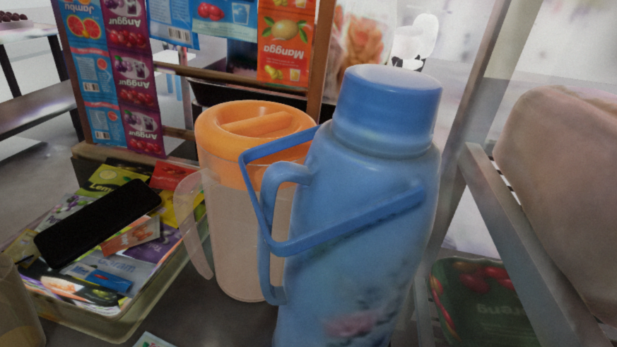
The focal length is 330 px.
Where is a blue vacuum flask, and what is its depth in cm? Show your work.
Position in the image: (338, 309)
Endpoints: (257, 276), (426, 247)
Span in the image = √((426 − 257)² + (276 − 247)²) = 171 px
True span ≈ 15.1 cm
Depth = focal length × true span ÷ span in the image = 330 × 15.1 ÷ 171 = 29.1 cm
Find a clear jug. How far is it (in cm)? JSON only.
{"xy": [229, 235], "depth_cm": 40.6}
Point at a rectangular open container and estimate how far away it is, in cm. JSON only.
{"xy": [116, 332], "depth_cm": 40.8}
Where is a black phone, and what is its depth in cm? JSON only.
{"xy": [87, 220], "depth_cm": 48.6}
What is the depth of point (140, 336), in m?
0.423
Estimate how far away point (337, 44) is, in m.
0.644
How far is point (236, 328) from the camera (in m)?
0.446
